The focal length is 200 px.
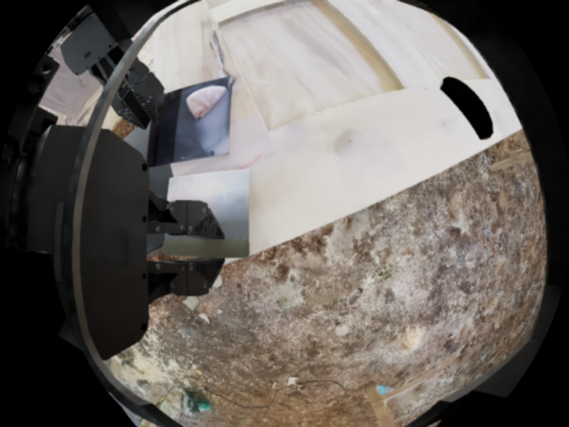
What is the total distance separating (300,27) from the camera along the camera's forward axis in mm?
232

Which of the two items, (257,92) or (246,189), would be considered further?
(257,92)

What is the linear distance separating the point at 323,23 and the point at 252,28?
0.125m

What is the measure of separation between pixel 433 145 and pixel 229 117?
0.275m

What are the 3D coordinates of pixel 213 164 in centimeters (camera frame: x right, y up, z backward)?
(-8.8, 6.1, -23.1)

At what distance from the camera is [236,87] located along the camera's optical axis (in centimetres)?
22.8

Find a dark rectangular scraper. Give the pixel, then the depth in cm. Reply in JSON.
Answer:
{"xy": [196, 141], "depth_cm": 23.0}

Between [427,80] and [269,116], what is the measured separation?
0.258 metres

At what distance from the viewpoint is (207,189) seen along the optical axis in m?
0.214

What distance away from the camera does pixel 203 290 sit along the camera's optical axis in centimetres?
14.6

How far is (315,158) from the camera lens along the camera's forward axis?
22.1 centimetres

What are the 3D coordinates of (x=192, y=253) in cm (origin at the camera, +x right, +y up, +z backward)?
(-10.1, -4.4, -19.8)

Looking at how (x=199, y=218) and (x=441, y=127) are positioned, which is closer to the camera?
(x=199, y=218)

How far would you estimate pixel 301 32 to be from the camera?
0.763ft

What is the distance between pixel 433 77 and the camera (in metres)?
0.203

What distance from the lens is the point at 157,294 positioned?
9.4 cm

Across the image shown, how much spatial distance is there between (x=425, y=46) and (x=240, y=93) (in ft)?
1.191

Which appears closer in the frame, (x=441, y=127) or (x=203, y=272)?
(x=203, y=272)
